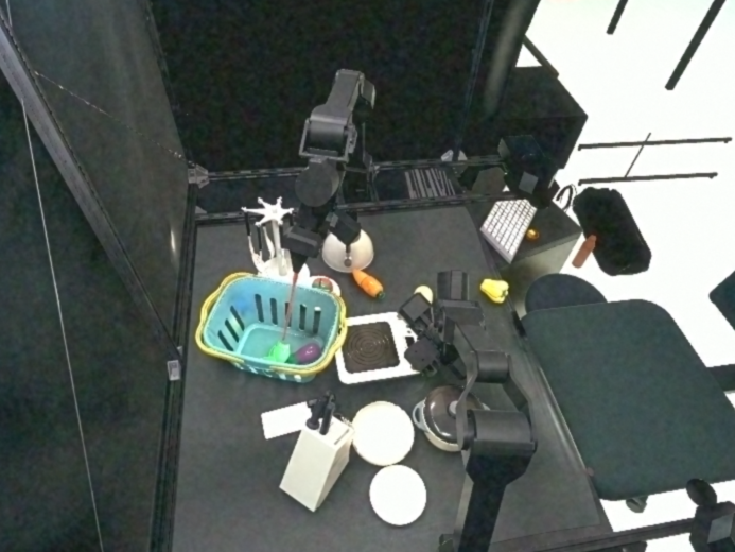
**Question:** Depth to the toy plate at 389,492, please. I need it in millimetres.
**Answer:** From where the picture was taken, the toy plate at 389,492 is about 819 mm away.

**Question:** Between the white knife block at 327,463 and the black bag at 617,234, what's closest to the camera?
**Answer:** Comparing how far the white knife block at 327,463 and the black bag at 617,234 are from the camera, the nearer is the white knife block.

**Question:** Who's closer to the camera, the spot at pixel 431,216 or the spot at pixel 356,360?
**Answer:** Of the spot at pixel 431,216 and the spot at pixel 356,360, the shallower in depth is the spot at pixel 356,360.

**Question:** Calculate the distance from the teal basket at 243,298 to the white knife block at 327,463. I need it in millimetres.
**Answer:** Going straight from the teal basket at 243,298 to the white knife block at 327,463 covers 393 mm.

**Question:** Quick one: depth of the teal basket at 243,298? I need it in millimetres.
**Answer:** The teal basket at 243,298 lies at roughly 975 mm from the camera.

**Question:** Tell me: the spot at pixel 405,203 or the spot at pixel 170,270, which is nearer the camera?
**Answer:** In this photo, of the spot at pixel 405,203 and the spot at pixel 170,270, the one closer to the camera is the spot at pixel 170,270.

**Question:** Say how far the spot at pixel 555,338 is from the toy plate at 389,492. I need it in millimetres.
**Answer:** The straight-line distance between the spot at pixel 555,338 and the toy plate at 389,492 is 743 mm.

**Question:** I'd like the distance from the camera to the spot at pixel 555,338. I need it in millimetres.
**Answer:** The spot at pixel 555,338 sits 1334 mm from the camera.

